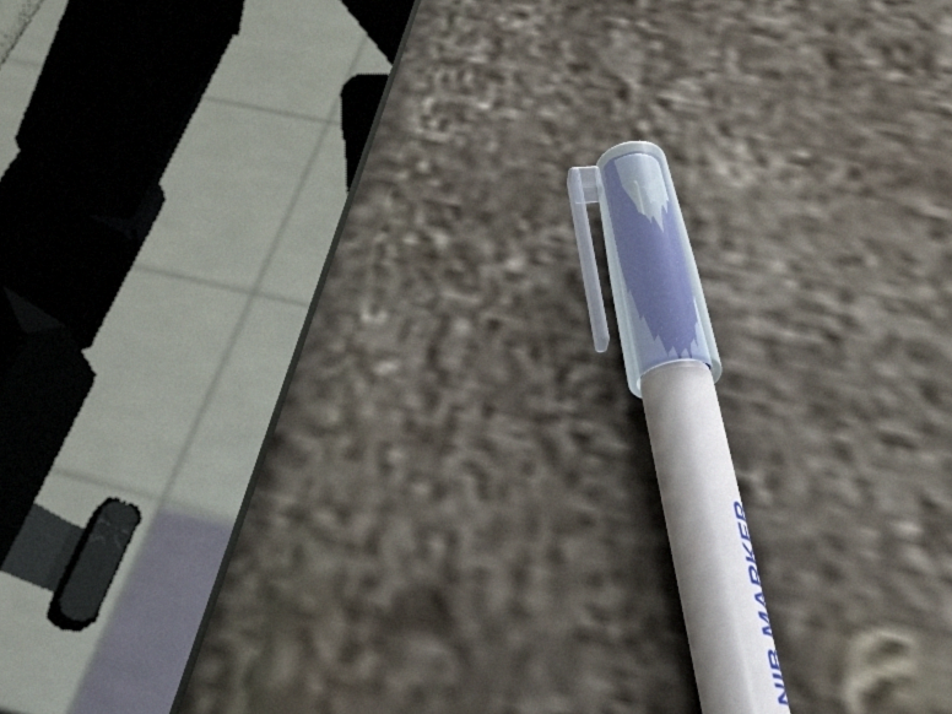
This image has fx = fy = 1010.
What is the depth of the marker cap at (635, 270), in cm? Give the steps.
Physical size: about 1.7 cm
Edge pixels: (584, 284), (694, 256)
Apparent size = sqrt((694 - 584)^2 + (284 - 256)^2) = 114 px
Distance = focal length * physical size / apparent size = 1010 * 1.7 / 114 = 15.1 cm
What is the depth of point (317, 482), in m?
0.146
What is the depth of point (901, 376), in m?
0.156
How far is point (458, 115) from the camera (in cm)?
18.2
